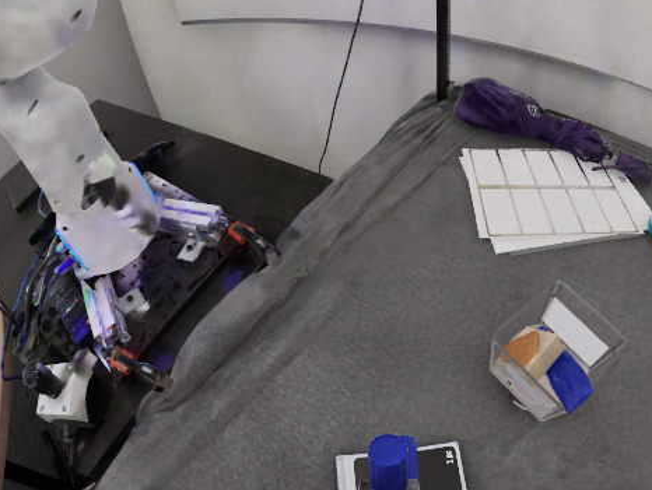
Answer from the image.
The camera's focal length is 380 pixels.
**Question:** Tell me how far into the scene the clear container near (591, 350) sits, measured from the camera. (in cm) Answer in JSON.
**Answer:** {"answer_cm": 30.2}

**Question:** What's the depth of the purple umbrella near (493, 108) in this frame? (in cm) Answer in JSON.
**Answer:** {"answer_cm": 59.8}

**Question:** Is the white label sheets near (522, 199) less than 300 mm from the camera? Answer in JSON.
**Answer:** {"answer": false}

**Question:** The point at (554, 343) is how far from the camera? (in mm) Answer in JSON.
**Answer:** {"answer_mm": 286}

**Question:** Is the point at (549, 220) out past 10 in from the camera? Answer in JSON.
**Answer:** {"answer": true}

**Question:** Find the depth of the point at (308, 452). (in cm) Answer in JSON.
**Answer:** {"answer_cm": 35.9}

